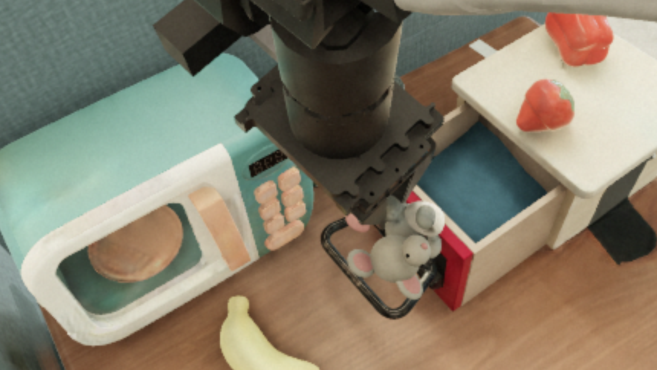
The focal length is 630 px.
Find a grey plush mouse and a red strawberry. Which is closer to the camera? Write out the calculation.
Grey plush mouse: at (401, 237), depth ≈ 41.0 cm
Red strawberry: at (552, 110), depth ≈ 45.3 cm
Comparison: 41.0 < 45.3
Answer: grey plush mouse
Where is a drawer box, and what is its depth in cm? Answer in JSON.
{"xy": [639, 101], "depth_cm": 49.7}
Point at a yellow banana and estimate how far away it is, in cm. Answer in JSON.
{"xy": [245, 332], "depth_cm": 48.0}
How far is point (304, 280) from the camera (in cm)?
53.6
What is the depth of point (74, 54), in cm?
44.2
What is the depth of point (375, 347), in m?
0.498
